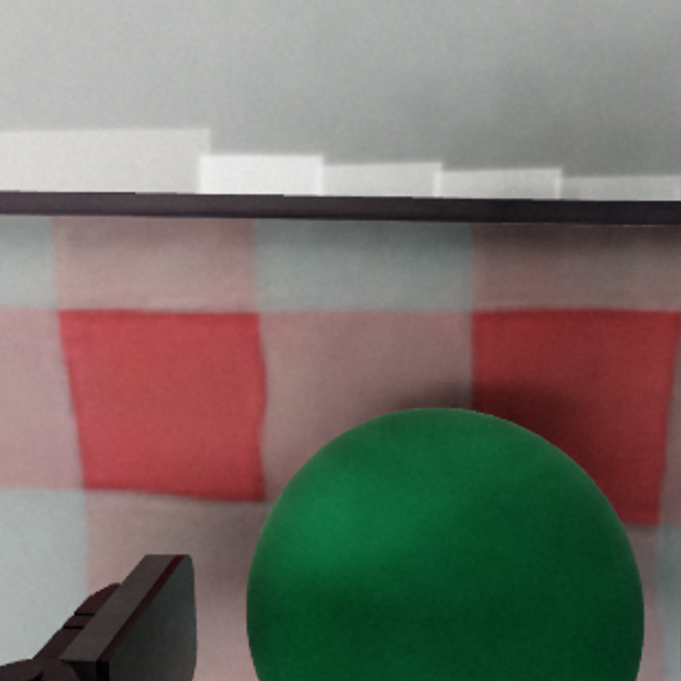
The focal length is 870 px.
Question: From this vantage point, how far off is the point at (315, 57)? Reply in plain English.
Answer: The point at (315, 57) appears at a camera distance of 15.9 centimeters.

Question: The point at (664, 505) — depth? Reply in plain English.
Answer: The z-distance from the camera to the point at (664, 505) is 16.9 centimeters.

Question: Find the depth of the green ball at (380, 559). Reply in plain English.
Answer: The range from the camera to the green ball at (380, 559) is 11.9 centimeters.

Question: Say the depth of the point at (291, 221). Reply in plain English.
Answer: From the lens, the point at (291, 221) is about 16.8 centimeters away.

